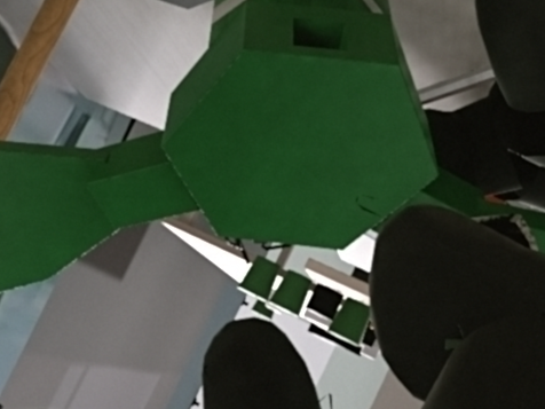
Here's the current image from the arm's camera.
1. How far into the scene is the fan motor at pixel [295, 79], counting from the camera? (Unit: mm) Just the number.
129
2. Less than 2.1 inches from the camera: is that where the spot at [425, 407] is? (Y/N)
N.
